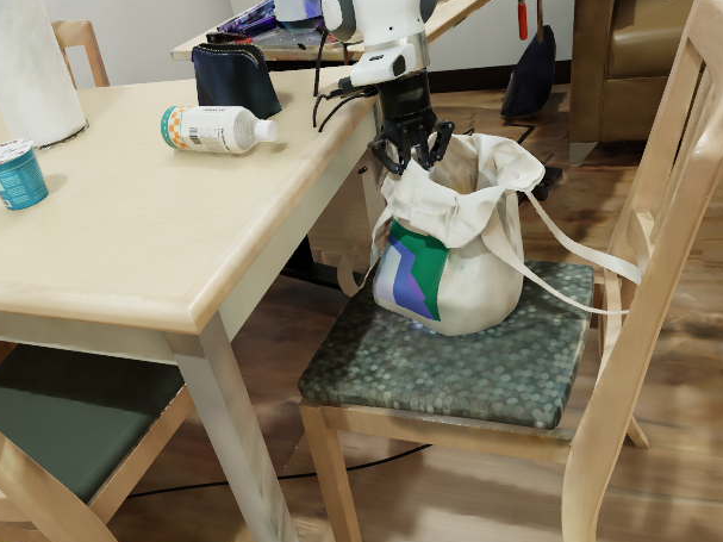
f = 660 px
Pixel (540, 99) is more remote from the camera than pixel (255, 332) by 86 centimetres.
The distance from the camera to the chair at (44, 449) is 98 centimetres.
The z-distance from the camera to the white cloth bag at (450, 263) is 100 centimetres.
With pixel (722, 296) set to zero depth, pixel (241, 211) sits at -89 centimetres.
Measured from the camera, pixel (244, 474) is 89 centimetres away.
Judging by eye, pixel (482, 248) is 100 centimetres from the camera.
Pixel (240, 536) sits 133 centimetres from the camera.
